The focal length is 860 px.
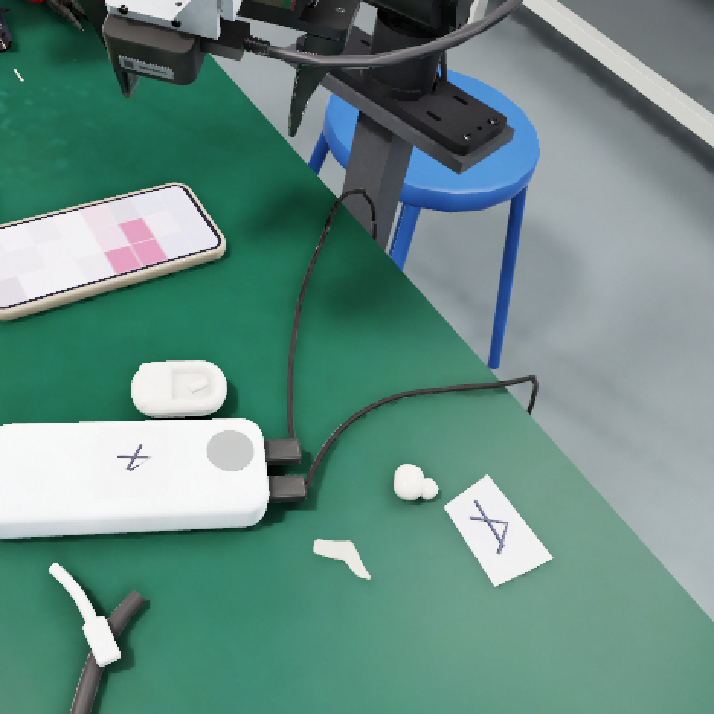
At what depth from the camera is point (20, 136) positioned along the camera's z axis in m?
0.66

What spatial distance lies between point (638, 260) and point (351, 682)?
157.8cm

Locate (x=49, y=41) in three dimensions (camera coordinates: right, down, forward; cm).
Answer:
(-27.6, -28.3, 74.8)

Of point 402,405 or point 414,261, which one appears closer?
point 402,405

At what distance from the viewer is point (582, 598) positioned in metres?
0.49

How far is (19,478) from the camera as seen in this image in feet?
1.47

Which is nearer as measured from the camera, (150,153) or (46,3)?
(150,153)

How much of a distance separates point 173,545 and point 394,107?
43.1cm

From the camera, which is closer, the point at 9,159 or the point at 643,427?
the point at 9,159

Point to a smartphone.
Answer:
(38,249)

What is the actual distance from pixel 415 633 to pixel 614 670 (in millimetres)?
107

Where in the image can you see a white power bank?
[211,488]

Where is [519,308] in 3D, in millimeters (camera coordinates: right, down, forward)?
(318, -95, 1691)

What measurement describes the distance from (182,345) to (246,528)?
0.14 metres

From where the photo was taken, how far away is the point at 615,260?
1.84 meters

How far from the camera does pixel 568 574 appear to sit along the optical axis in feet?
1.64

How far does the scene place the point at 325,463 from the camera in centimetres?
51.8

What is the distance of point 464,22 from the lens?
0.70 meters

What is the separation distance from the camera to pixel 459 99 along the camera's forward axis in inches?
29.61

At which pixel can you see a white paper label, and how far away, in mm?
(504, 560), 496 mm

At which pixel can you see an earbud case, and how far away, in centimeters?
(150,394), 50.2 centimeters
